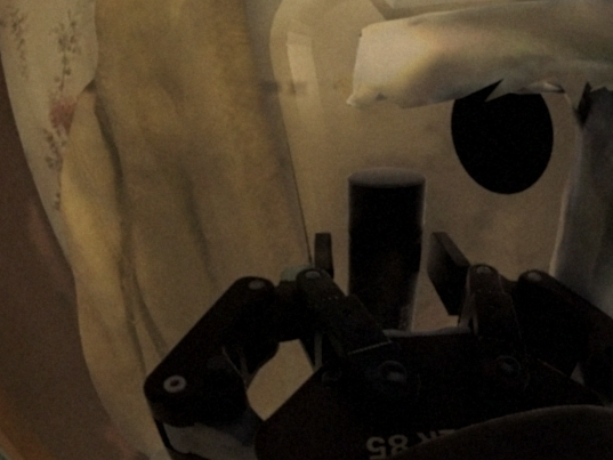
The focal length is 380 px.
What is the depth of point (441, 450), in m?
0.038
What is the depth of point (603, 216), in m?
0.091
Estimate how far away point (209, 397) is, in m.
0.076
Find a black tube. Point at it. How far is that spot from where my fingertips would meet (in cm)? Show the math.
Where the fingertips would meet: at (379, 251), depth ≈ 17.3 cm
Black tube: at (380, 234), depth ≈ 14.5 cm
Forward = object depth − fingertip depth = 14.5 − 17.3 = -2.8 cm
Right of the fingertips ≈ -0.5 cm
Down from the fingertips ≈ -0.7 cm
Straight-line distance = √(forward² + right² + down²) = √((-2.8)² + (-0.5)² + (-0.7)²) = 2.9 cm
